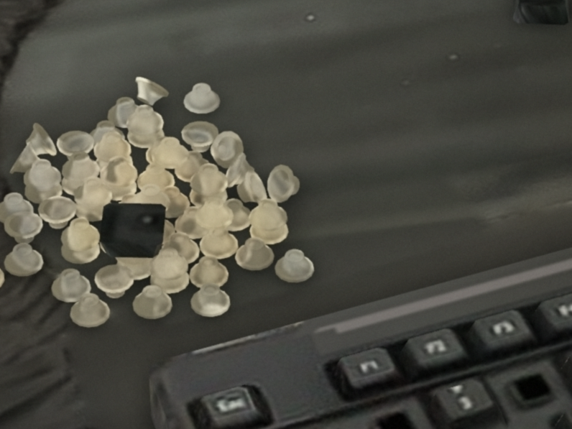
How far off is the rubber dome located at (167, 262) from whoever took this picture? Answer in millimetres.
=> 756mm
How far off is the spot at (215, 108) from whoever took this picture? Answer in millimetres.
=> 821mm
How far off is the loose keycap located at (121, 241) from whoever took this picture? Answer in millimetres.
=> 752mm
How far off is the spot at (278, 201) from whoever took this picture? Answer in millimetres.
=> 788mm
